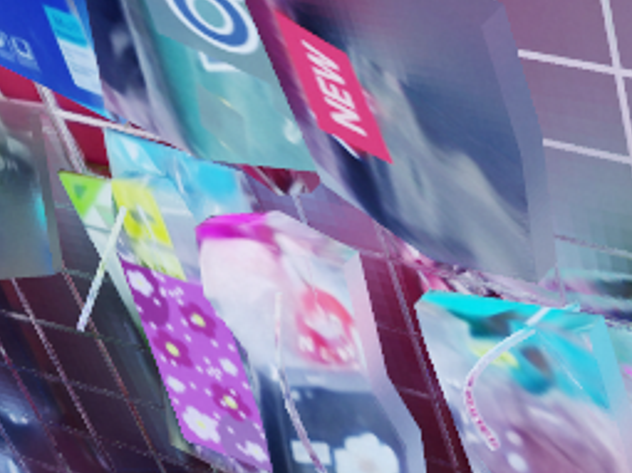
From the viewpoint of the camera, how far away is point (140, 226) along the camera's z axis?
2.419 feet

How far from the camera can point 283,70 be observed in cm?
52.1

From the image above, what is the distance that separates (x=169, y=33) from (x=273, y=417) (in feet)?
0.647

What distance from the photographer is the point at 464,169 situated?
0.493 m

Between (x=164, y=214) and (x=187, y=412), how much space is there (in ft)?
0.481

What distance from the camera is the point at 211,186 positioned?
721 millimetres

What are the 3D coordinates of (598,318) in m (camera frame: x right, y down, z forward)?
(0.109, 0.031, 0.591)

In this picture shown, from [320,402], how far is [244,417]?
119 mm

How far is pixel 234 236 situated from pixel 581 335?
154mm

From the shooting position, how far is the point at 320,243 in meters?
0.633

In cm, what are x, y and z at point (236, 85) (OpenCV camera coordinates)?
(-2.8, -5.5, 57.2)

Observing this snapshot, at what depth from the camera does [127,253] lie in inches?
29.96

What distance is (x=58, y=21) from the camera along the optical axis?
0.644 m

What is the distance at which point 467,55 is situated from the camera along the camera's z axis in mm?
457

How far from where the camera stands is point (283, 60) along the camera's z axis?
0.517 metres

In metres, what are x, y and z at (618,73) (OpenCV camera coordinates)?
(0.117, -0.063, 0.595)
